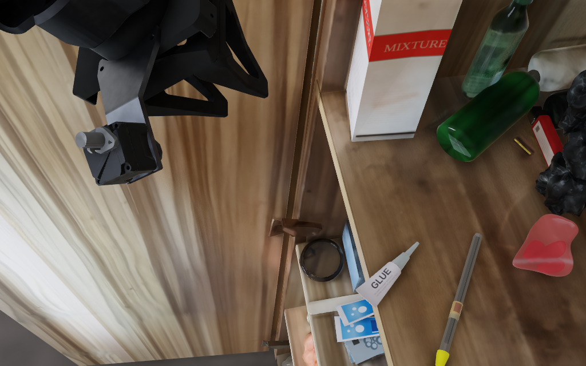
Camera-to-pen seen at (472, 253) range? Give it in metres. Reply in plain English.

Its depth is about 0.463m.

What's the distance from my viewpoint to the round black mirror seen at (324, 258)? Give it in metres. Reply in plain English.

Roughly 0.877m from the viewpoint.

From this vantage point, how far off is the translucent red wedge seen at (551, 246)? Give it in metres. Reply in plain English.

Close to 0.465m.

What's the camera depth reading for the red lighter seen at (547, 134)? Give it in metres. Reply in plain English.

That's 0.519m.

